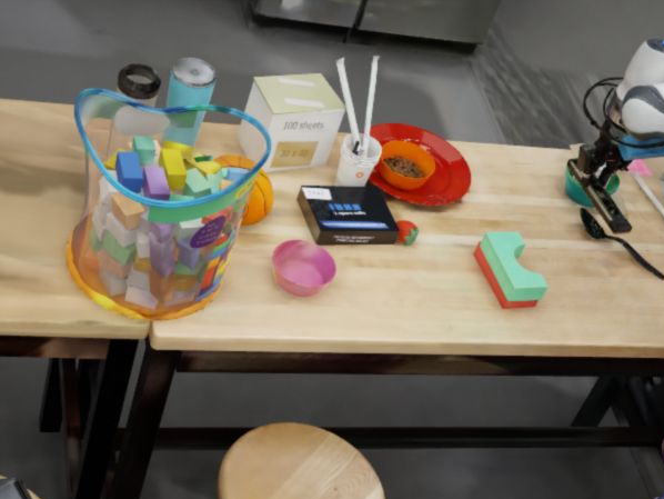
<question>Less than 100 cm from the camera: is that where the flat black box located at 333,212 is?
[A] No [B] Yes</question>
<answer>A</answer>
<question>How far away does the wrapped straw located at 372,72 sit from the point where this was shot?
[A] 558 cm [B] 261 cm [C] 2565 cm [D] 1197 cm</question>
<answer>B</answer>
<question>How far are the light green block located at 527,285 and the black spoon located at 589,222 from each other?
[A] 59 cm [B] 36 cm</question>
<answer>B</answer>
<question>What distance is the black spoon located at 589,222 from the camera at?
[A] 414 cm [B] 614 cm [C] 279 cm [D] 910 cm</question>
<answer>C</answer>
